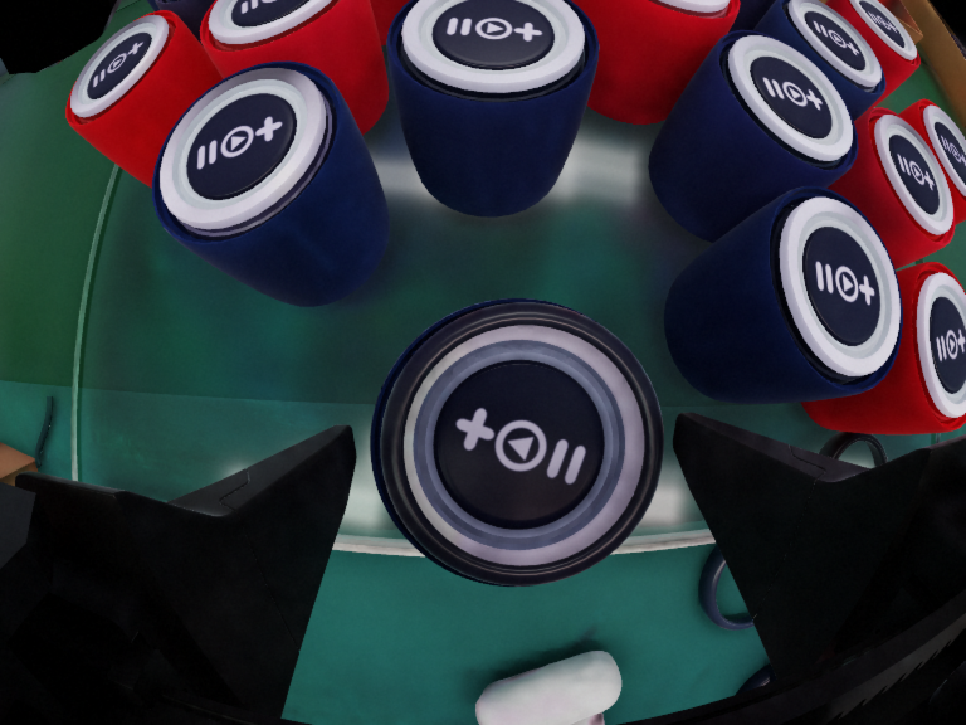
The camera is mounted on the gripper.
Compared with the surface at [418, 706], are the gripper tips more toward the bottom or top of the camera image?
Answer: top
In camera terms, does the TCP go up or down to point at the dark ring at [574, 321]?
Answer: up
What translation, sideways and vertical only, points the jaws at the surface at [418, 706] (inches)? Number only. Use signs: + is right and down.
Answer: (-2.0, 9.3)
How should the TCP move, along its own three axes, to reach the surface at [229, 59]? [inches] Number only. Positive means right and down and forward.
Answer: (-4.8, -5.4, 3.1)
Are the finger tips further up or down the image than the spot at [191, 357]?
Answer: down
